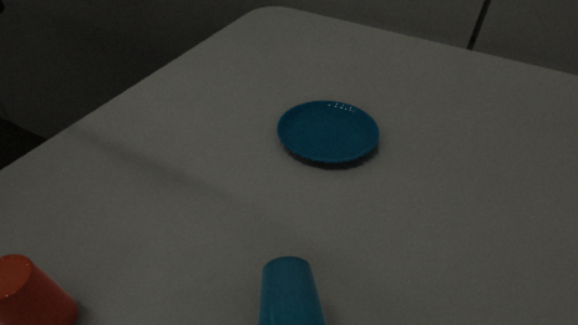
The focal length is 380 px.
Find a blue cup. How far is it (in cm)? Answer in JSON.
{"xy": [285, 313], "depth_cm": 19.7}
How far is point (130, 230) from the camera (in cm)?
30.4
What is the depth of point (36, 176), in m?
0.345
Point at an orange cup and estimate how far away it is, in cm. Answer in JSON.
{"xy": [51, 313], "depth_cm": 23.1}
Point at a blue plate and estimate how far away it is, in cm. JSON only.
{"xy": [340, 121], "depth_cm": 39.3}
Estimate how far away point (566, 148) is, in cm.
37.2
